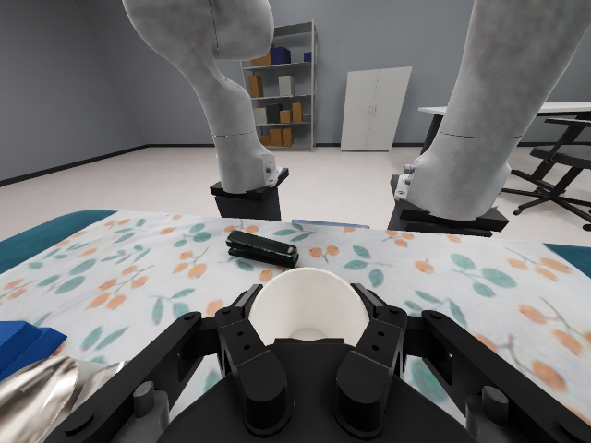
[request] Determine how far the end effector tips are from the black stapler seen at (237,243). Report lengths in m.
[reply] About 0.163 m.
